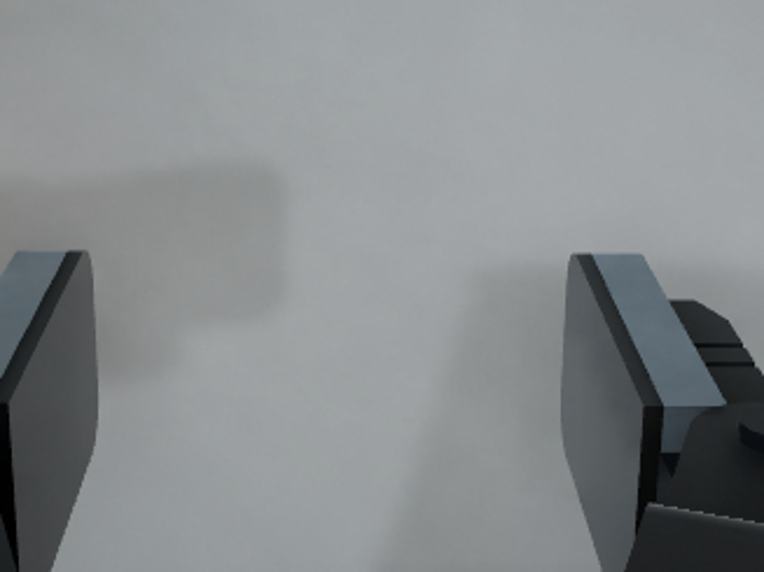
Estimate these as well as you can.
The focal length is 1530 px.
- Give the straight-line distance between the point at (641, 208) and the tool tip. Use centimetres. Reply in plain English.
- The point at (641, 208) lies roughly 6.5 centimeters from the fingertips.
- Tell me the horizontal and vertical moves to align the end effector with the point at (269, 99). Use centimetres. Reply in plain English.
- The end effector points straight at the point at (269, 99) after shifting 0.8 centimeters left and 1.3 centimeters up.
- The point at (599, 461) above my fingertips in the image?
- No.
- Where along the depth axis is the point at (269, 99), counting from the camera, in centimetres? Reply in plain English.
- The depth of the point at (269, 99) is 19.8 centimeters.
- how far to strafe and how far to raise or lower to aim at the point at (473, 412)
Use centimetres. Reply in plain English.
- Before approaching the point at (473, 412), the arm must first move 1.9 centimeters right and 3.2 centimeters down.
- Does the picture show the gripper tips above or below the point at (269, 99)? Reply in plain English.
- The gripper tips appear below the point at (269, 99) in the picture.
